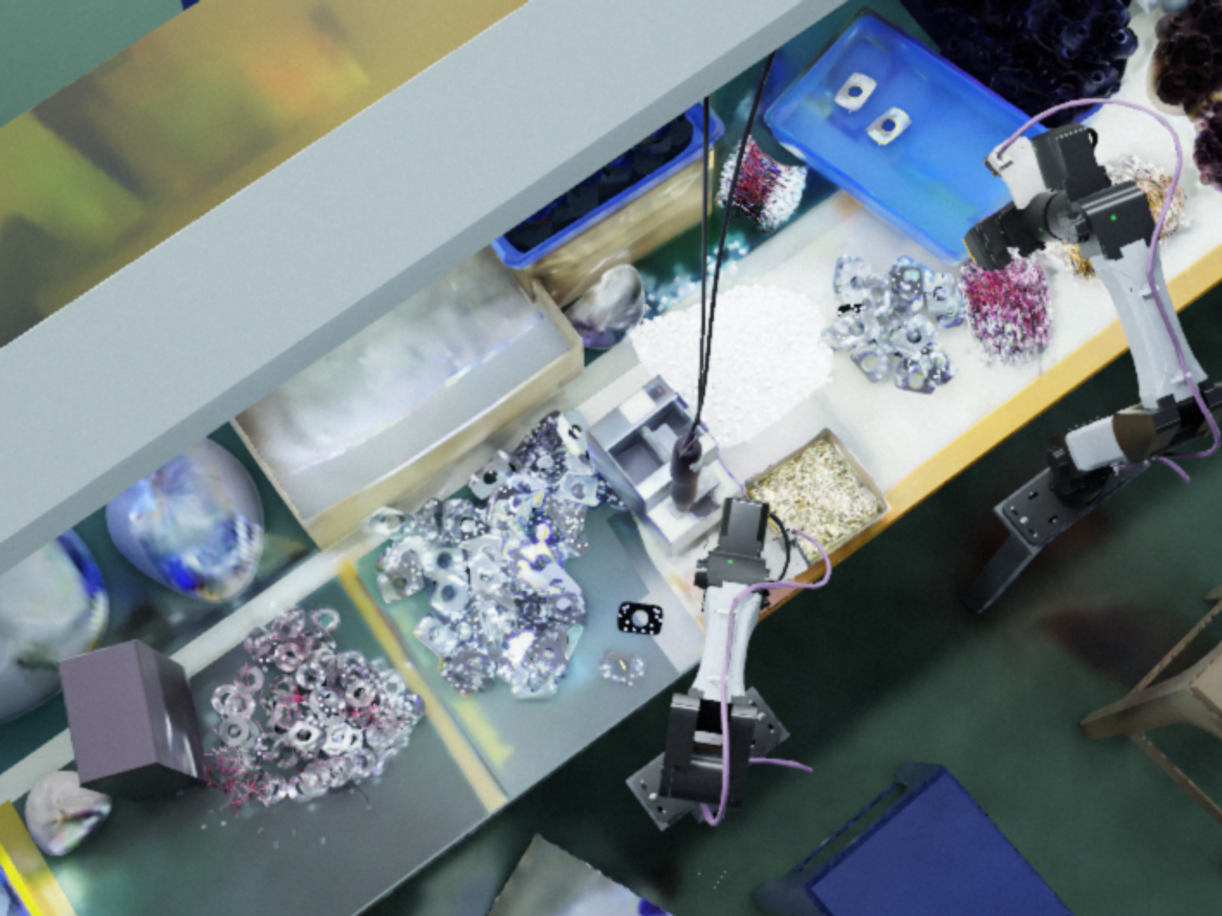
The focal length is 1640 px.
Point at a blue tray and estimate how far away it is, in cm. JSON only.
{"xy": [944, 196], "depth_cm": 237.1}
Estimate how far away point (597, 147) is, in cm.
109.5
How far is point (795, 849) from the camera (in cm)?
286.2
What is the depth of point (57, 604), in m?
2.19
